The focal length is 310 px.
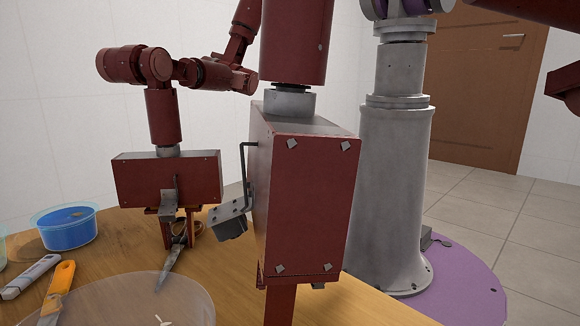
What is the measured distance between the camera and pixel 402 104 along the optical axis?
24.38 inches

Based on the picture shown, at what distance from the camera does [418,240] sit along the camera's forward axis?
72.0 cm

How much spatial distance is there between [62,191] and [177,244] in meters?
1.291

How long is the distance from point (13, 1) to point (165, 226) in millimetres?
1355

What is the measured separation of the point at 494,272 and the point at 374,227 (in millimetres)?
895

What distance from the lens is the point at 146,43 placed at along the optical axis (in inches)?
63.35

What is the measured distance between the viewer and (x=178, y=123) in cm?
47.8

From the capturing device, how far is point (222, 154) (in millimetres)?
2107

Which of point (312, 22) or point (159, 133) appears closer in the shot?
point (312, 22)

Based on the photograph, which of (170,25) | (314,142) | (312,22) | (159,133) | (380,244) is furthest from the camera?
(170,25)

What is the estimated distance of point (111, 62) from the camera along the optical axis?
1.472 ft

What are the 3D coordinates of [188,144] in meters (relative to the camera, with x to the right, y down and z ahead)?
(-0.634, -0.118, 1.903)

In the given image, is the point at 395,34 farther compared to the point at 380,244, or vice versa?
the point at 380,244

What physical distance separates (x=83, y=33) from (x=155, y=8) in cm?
38.5

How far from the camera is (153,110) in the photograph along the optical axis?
17.82 inches

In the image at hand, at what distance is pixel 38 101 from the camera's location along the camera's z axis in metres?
1.336

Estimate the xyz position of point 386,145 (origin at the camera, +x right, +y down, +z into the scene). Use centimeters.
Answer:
(20.2, -3.8, 64.2)

